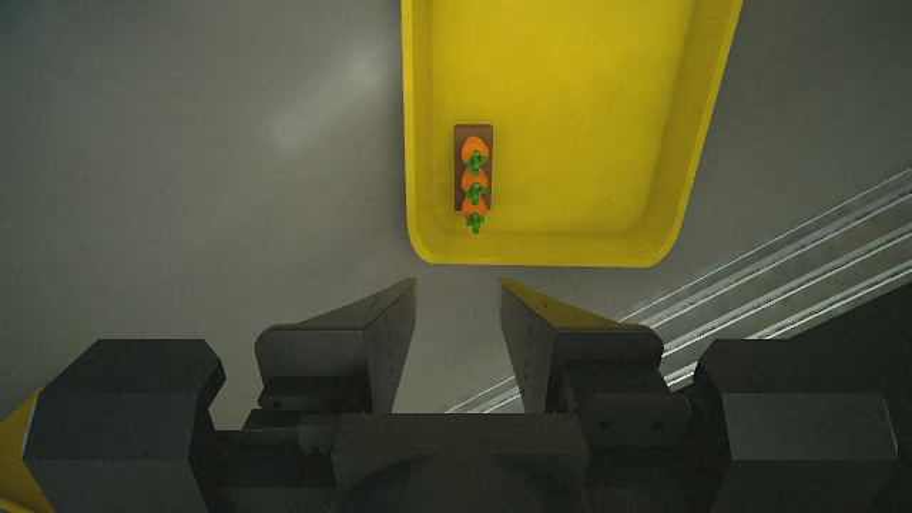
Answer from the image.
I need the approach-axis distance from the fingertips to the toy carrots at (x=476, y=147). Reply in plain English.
The along-axis distance from the fingertips to the toy carrots at (x=476, y=147) works out to 7.0 centimeters.
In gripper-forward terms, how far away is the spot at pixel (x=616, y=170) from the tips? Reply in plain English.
For the fingertips to be even with the spot at pixel (x=616, y=170), the arm must advance 10.5 centimeters.
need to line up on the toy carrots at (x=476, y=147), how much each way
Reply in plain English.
Pointing the fingers straight at the toy carrots at (x=476, y=147) calls for a shift of 1.0 centimeters to the right and 3.9 centimeters up.
